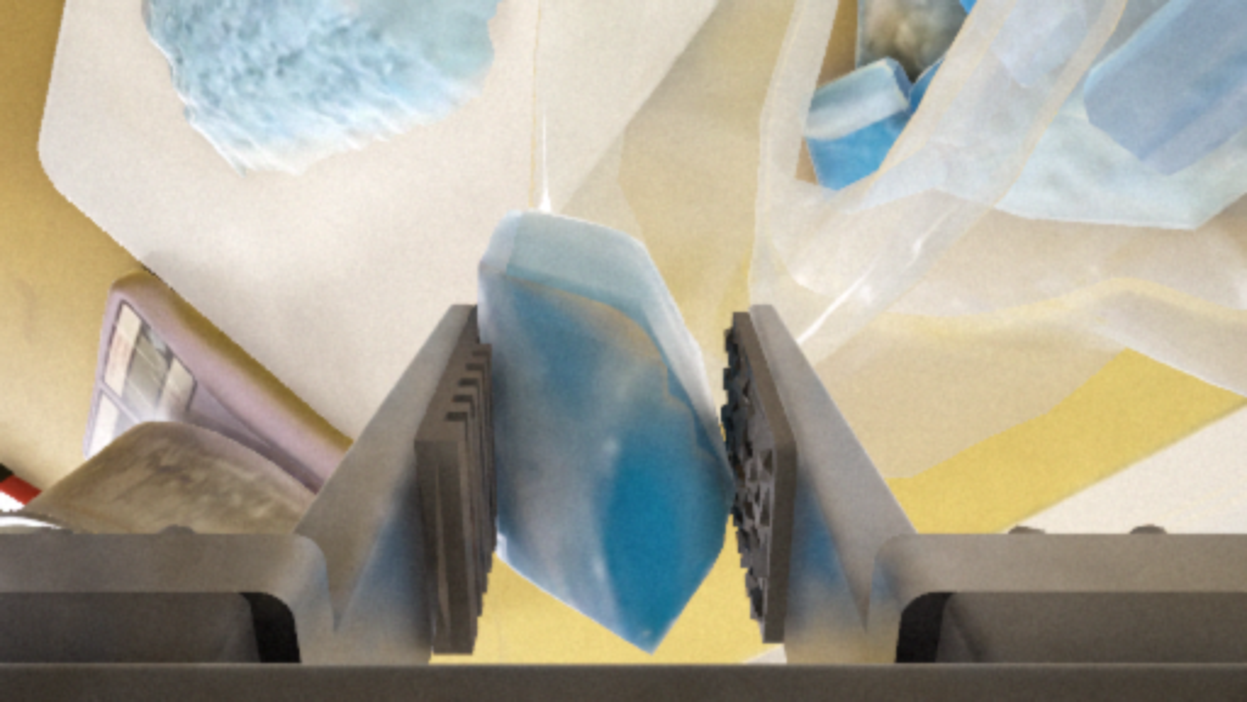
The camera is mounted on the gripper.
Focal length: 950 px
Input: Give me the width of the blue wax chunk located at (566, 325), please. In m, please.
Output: 0.03 metres
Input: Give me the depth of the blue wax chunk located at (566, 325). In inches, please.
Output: 4 inches
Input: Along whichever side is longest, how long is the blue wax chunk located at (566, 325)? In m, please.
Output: 0.05 metres
